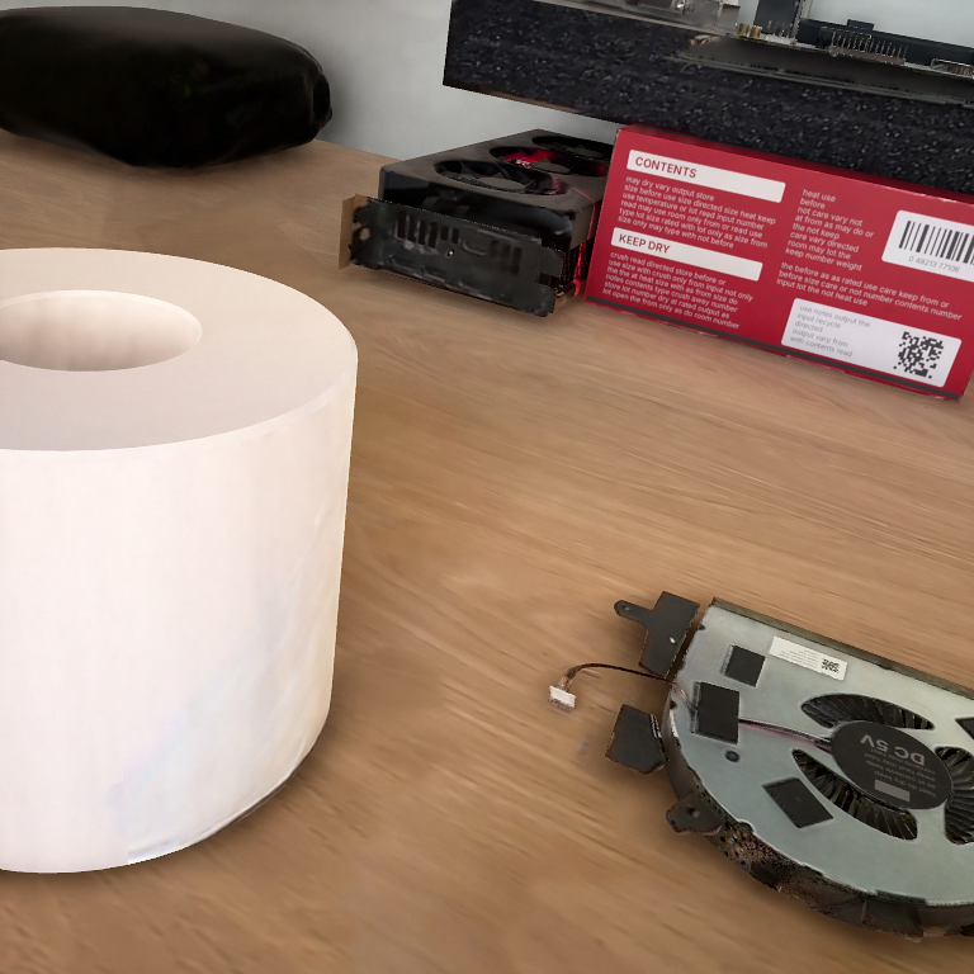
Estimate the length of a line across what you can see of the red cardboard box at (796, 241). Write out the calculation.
True span ≈ 10.3 cm
Endpoints: (772, 353), (814, 162)
Apparent span = √((814 − 772)² + (353 − 162)²) = 196 px
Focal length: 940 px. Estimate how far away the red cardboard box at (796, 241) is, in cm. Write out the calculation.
Depth = focal length × true span ÷ apparent span = 940 × 10.3 ÷ 196 = 49.4 cm
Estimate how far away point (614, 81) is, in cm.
54.8
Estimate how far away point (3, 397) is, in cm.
15.8
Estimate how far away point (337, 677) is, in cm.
25.2
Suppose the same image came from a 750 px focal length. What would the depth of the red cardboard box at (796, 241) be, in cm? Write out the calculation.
Depth = focal length × true span ÷ apparent span = 750 × 10.3 ÷ 196 = 39.4 cm
